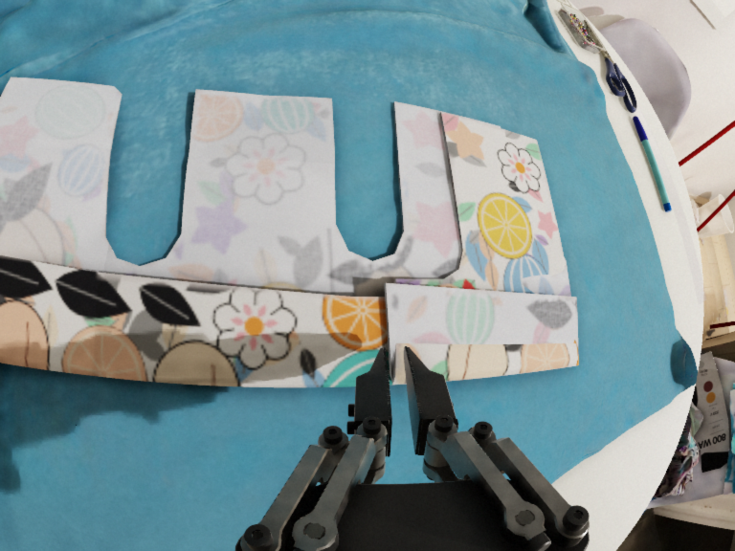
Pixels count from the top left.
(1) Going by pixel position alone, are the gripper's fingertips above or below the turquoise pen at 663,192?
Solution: below
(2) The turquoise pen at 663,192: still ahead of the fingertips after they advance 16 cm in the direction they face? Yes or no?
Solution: yes
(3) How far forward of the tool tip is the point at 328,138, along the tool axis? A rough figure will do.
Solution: 8 cm
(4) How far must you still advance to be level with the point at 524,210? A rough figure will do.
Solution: 10 cm
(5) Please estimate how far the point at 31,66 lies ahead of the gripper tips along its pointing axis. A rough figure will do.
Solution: 4 cm
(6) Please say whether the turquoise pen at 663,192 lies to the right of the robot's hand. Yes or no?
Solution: yes
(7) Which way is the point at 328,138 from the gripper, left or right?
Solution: left
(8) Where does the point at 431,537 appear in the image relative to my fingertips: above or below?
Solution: below
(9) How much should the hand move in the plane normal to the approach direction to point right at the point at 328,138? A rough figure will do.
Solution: 4 cm left / 10 cm up
